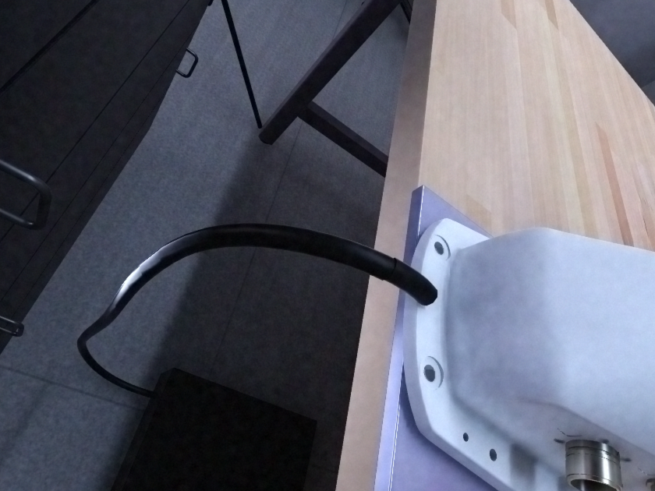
<question>delta depth the spot at x=285, y=63 vs the spot at x=185, y=248? Use cm.</question>
<answer>124.8 cm</answer>
<question>What is the direct line distance between the spot at x=89, y=466 and the spot at x=185, y=248? Use cm.</question>
<answer>74.6 cm</answer>
<question>Measure the spot at x=69, y=326 to the spot at x=288, y=412, straight line. Use cm.</question>
<answer>48.1 cm</answer>
<question>Is it the case that the spot at x=288, y=412 lies farther from the camera than the spot at x=329, y=195?</question>
<answer>No</answer>
<question>Judge whether the spot at x=593, y=273 lies more than 48 cm away from the camera.</question>
<answer>No</answer>
<question>What depth would a depth sensor at the camera report for the spot at x=89, y=466? Use cm.</question>
<answer>76.8 cm</answer>
<question>At what distance from the camera does the spot at x=69, y=326 appear? Use cm.</question>
<answer>82.9 cm</answer>
